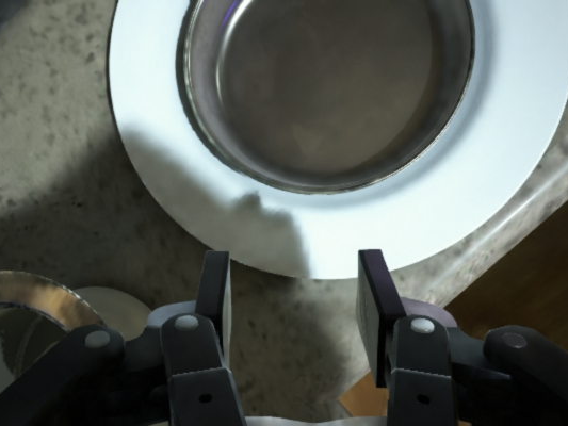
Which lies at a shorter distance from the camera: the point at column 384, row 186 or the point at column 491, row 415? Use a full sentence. Of the point at column 491, row 415 and the point at column 384, row 186, the one nearer the lens is the point at column 491, row 415.
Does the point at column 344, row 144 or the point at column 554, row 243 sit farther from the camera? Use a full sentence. Between the point at column 344, row 144 and the point at column 554, row 243, the one lying at greater depth is the point at column 554, row 243.
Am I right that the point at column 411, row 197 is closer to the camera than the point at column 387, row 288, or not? Nope
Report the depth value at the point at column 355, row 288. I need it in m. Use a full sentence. The point at column 355, row 288 is at a depth of 0.295 m.
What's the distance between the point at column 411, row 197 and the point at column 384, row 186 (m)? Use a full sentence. The segment joining the point at column 411, row 197 and the point at column 384, row 186 has a length of 0.016 m.
